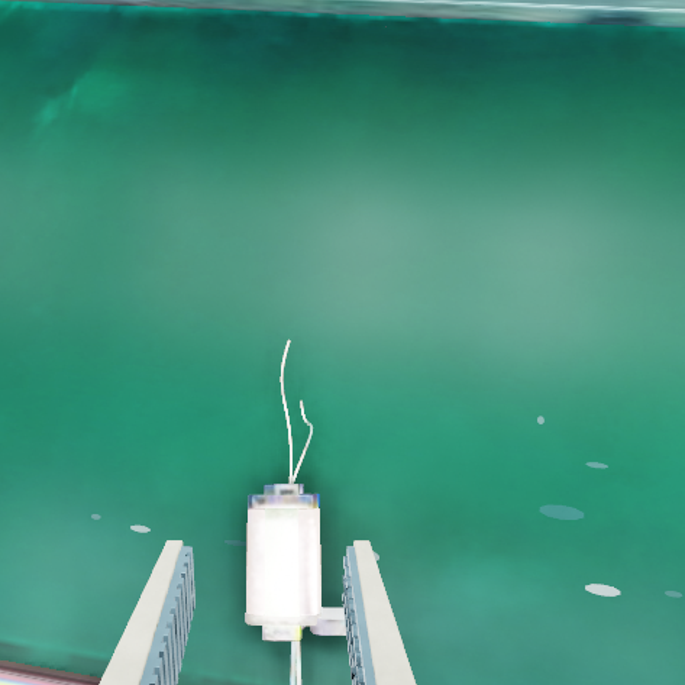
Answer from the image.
<question>How far left or right of the fingertips is the point at (603, 164)?
(A) 13.5 cm to the right
(B) 13.5 cm to the left</question>
<answer>(A) 13.5 cm to the right</answer>
<question>How much should the claw move across and up or down to aim at the white cylindrical component at (286, 598)?
(A) 0.4 cm to the right, 2.6 cm up
(B) 0.4 cm to the right, 2.6 cm down</question>
<answer>(B) 0.4 cm to the right, 2.6 cm down</answer>
<question>Up or down from the gripper's aim in the wrist cam: how far to the point at (603, 164)?
(A) 11.1 cm up
(B) 11.1 cm down</question>
<answer>(A) 11.1 cm up</answer>
<question>Left or right of the gripper: the point at (600, 484)?
(A) left
(B) right</question>
<answer>(B) right</answer>
<question>Ignoring left-right and up-down, how far ahead of the fingers along the gripper's pointing direction is the white cylindrical component at (286, 598)?
(A) 2.1 cm
(B) 6.3 cm
(C) 11.0 cm
(D) 3.6 cm</question>
<answer>(A) 2.1 cm</answer>
